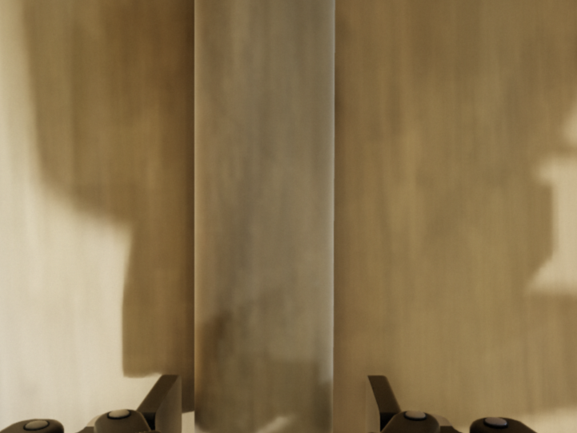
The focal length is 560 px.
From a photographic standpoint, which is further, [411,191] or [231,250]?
[411,191]

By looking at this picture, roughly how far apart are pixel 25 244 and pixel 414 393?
149mm

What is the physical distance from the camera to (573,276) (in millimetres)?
227

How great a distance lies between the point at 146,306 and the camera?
0.628ft

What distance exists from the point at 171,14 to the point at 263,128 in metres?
0.067

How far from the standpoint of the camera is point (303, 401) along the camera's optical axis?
160 mm

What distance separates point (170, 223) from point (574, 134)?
6.43 inches

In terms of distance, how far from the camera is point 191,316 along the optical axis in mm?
195

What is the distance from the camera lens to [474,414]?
0.219 meters

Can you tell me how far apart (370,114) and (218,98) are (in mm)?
70

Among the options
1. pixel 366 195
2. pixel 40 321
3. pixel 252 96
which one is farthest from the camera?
pixel 366 195

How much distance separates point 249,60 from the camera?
154 mm

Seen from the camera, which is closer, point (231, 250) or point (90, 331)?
point (231, 250)

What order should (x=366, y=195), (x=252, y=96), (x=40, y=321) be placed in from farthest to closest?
(x=366, y=195) → (x=40, y=321) → (x=252, y=96)

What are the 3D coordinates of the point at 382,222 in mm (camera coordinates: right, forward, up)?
(35, 209, -2)

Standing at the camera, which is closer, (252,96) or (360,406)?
(252,96)

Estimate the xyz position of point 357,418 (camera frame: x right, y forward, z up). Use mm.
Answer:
(26, 209, -75)

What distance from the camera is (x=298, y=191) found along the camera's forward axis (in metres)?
0.157

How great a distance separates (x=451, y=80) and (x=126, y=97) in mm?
120

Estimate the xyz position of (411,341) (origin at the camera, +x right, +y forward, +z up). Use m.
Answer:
(0.047, 0.212, -0.047)

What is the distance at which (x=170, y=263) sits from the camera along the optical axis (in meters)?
0.193

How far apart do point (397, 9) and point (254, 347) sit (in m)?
0.134

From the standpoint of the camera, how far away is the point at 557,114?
0.733ft
